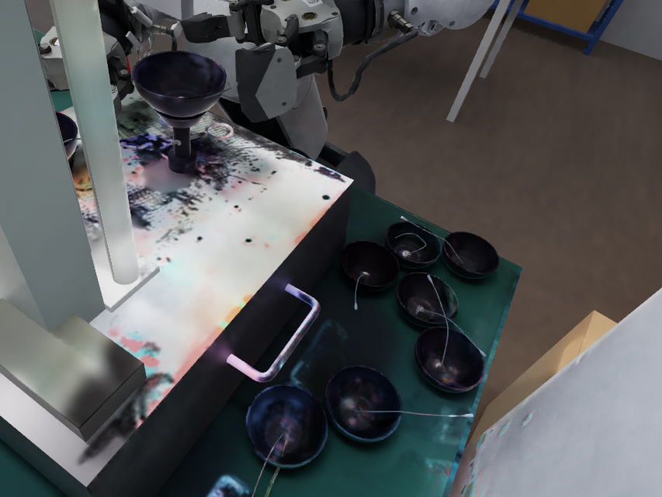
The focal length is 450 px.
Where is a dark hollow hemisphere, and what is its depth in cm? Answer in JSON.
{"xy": [158, 77], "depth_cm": 40.6}
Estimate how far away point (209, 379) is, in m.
0.360
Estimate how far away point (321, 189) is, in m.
0.456
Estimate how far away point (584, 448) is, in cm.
30.3
